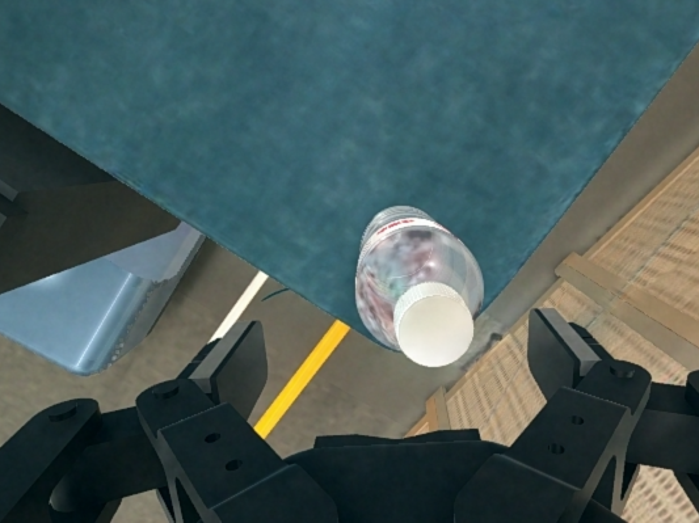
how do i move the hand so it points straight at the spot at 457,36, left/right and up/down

right: 4.8 cm; up: 13.6 cm

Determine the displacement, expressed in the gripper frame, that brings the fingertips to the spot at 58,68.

left: 25.7 cm; up: 11.1 cm; forward: 24.2 cm

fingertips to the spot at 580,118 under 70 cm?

yes

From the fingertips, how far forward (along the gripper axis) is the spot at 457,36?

24.2 cm

